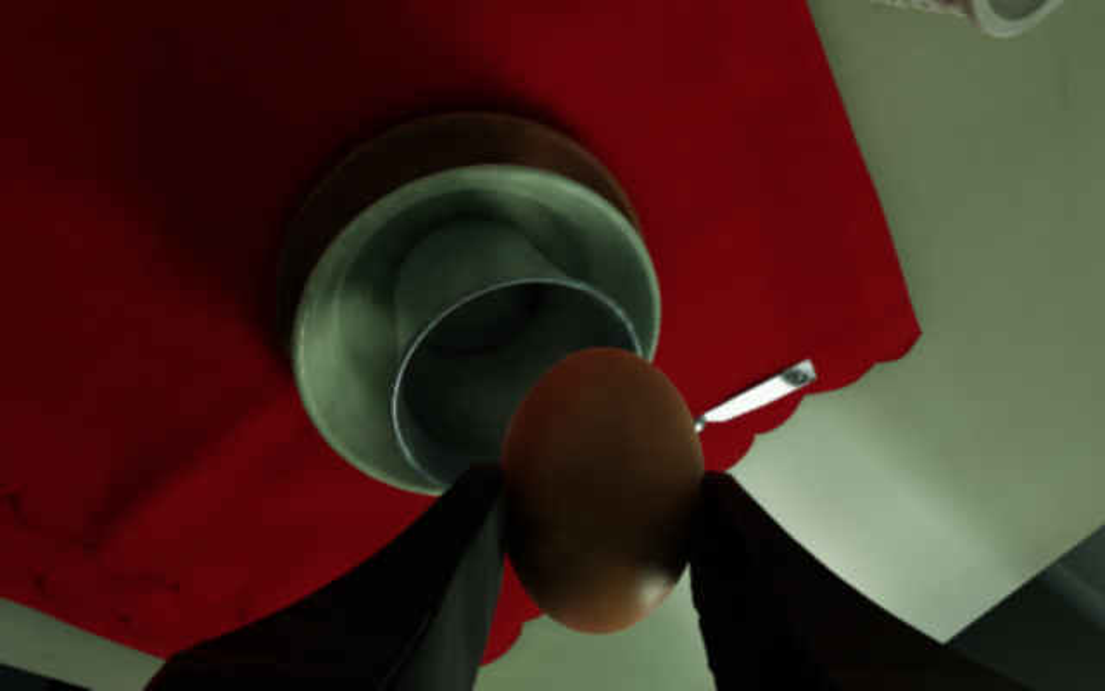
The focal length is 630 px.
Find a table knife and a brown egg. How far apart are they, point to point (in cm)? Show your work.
Table knife: pixel (801, 374), depth ~ 34.7 cm
Brown egg: pixel (625, 437), depth ~ 10.6 cm
Offset across the image ~ 12.6 cm
Depth offset = 34.7 - 10.6 = 24.1 cm
Total distance = sqrt(offset across the image**2 + depth offset**2) = sqrt(12.6**2 + 24.1**2) = 27.2 cm
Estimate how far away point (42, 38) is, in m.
0.182
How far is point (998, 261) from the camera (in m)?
0.364
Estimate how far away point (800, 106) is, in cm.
26.0
